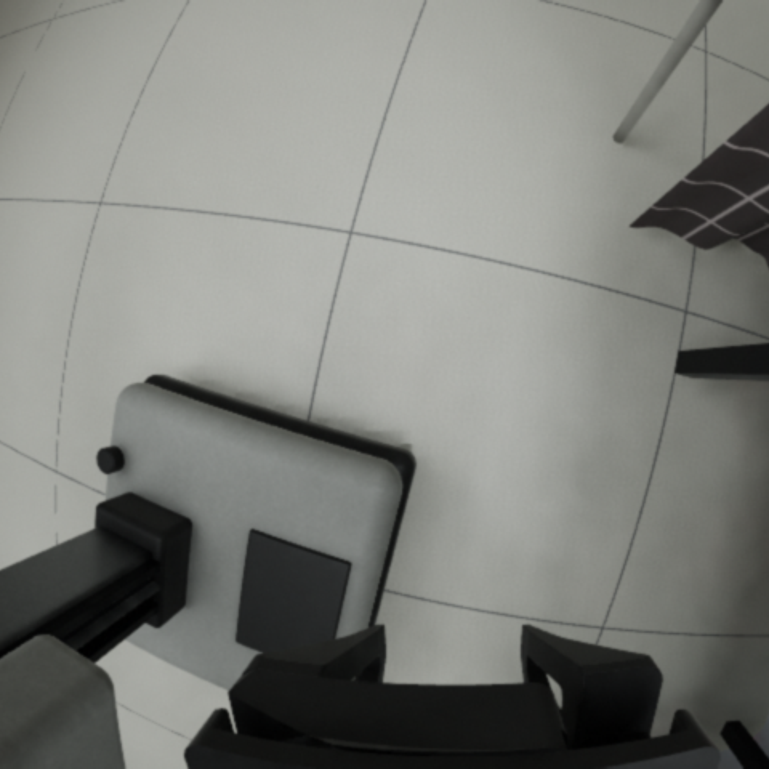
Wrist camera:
Taken left-right from the claw, pixel x=60, y=726 is located 273 mm left.
Projected onto the approach axis, the distance from the fingertips to pixel x=60, y=726 comes to 23 mm.
Looking through the wrist camera, the vertical separation between the gripper's forward line and pixel x=60, y=726 is 141 mm down.
